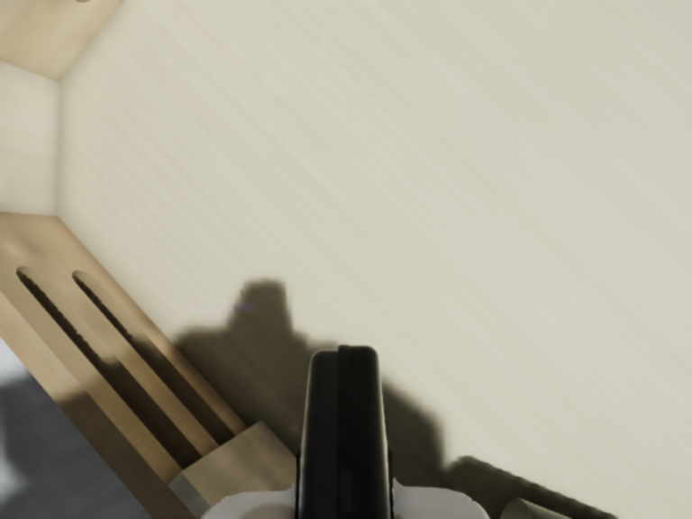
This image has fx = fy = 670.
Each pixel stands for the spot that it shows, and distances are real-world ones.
Operator: Between the point at [133, 71] and the point at [67, 211], what's the distance? Reply in plain English.
Robot: Estimated: 5.0 centimeters.
Operator: How far is the point at [623, 426] from where the picture was taken? Reply in plain English.
Robot: The camera is 17.6 centimeters from the point at [623, 426].
Operator: Using depth, how far is the point at [94, 173] from the point at [683, 483]? Reply in plain English.
Robot: 19.4 centimeters or so.
Operator: ok so the point at [595, 6] and the point at [369, 386], which one is further away from the camera in this shot
Reply in plain English.
Robot: Farther: the point at [595, 6]
Operator: I wonder if the point at [683, 483] is further away from the camera than the point at [94, 173]. Write 1 for yes and 0 for no.
Robot: 0
Operator: Quick one: depth of the point at [133, 71]? Reply in plain English.
Robot: Depth: 21.2 centimeters.
